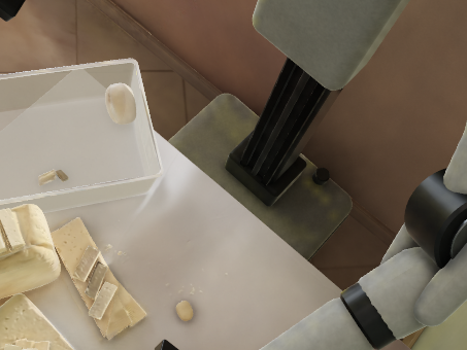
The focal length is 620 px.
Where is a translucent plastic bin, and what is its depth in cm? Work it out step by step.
Pixel: (125, 161)
Opposite edges: (49, 67), (68, 208)
Apparent span = √((68 − 49)² + (208 − 67)²) = 142 px
Actual span ≈ 20.7 cm
Distance = focal length × actual span ÷ apparent span = 620 × 20.7 ÷ 142 = 90.4 cm
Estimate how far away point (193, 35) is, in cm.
173.5
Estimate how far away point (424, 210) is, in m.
0.558
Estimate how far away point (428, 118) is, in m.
1.340
